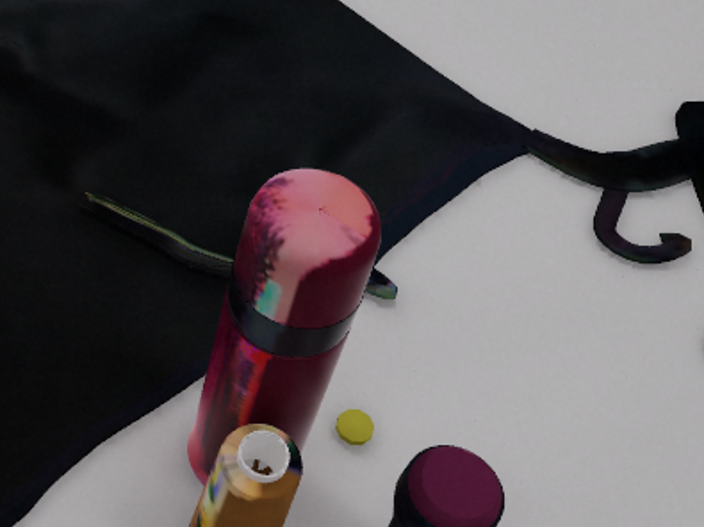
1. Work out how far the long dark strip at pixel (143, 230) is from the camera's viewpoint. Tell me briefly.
I'd say 79.8cm.
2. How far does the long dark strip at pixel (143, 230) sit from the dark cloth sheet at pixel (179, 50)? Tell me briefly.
That's roughly 19.0cm.
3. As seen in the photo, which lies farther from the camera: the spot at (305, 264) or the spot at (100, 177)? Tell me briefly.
I think the spot at (100, 177).
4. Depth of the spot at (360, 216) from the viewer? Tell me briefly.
Its depth is about 54.3cm.
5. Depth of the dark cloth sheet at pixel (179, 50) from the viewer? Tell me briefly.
About 91.6cm.
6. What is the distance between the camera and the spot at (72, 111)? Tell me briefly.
I'd estimate 85.6cm.
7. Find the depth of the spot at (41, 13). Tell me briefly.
91.0cm.
